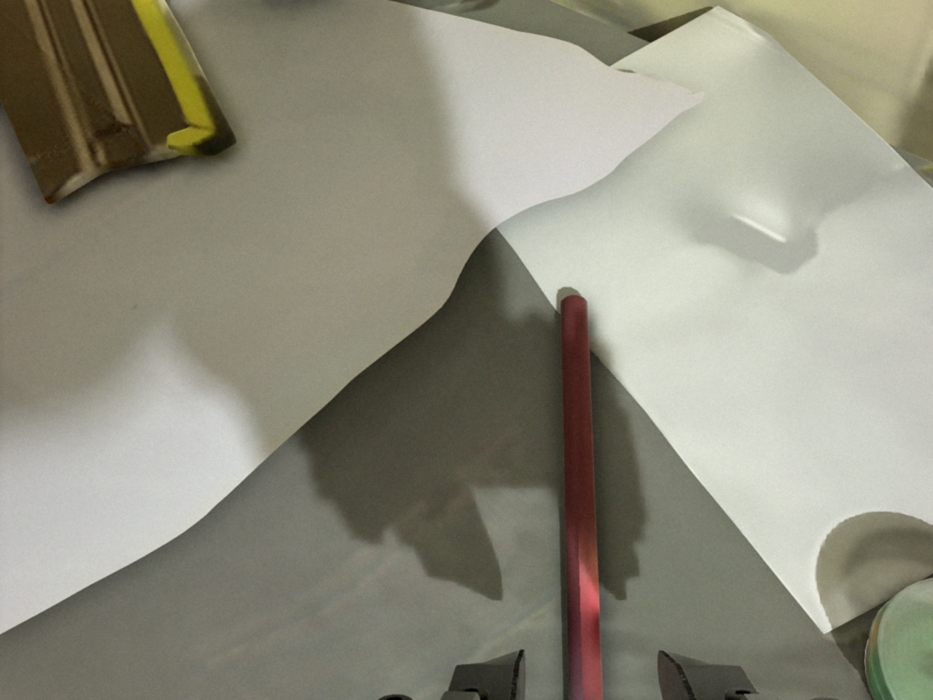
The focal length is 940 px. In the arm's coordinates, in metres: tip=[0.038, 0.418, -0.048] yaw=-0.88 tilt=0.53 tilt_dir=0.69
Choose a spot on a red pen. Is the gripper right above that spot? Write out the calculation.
Red pen: at (581, 623)
Spot straight below the gripper: (589, 678)
Offset right in the image ≈ -0.001 m
Offset up in the image ≈ 0.014 m
Image right, in the arm's axes = (cos(yaw), sin(yaw)) = (cos(-0.88), sin(-0.88)) = (0.637, -0.771)
Image up, in the arm's axes = (-sin(yaw), cos(yaw)) = (0.771, 0.637)
Move = offset right × image right + offset up × image up = -0.001 × (0.637, -0.771) + 0.014 × (0.771, 0.637) = (0.010, 0.010) m
Goal = tip + move = (0.038, 0.418) + (0.010, 0.010) = (0.048, 0.428) m
Length of the move = √(0.010² + 0.010²) = 0.014 m
Lined up (within 0.02 m)? 0.014 < 0.02, so yes
